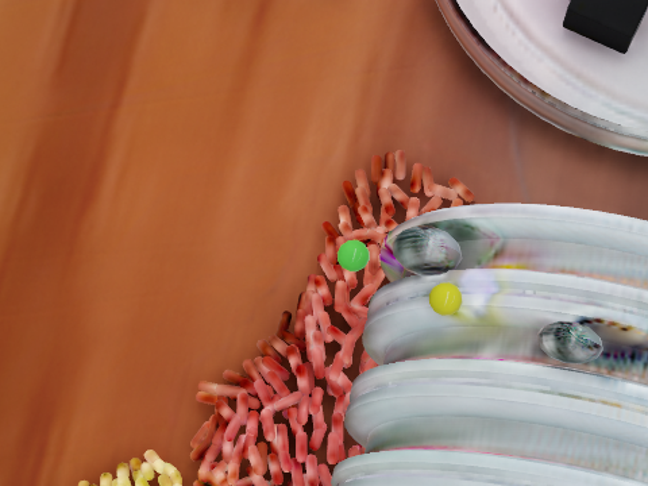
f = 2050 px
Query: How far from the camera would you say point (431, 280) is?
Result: 25.7 centimeters
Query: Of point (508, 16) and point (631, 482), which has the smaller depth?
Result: Point (631, 482)
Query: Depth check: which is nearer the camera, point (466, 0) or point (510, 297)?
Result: Point (510, 297)
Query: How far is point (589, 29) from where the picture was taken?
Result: 45.0 centimeters
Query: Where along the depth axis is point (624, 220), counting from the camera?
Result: 24.9 centimeters
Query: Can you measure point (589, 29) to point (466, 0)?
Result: 2.8 centimeters
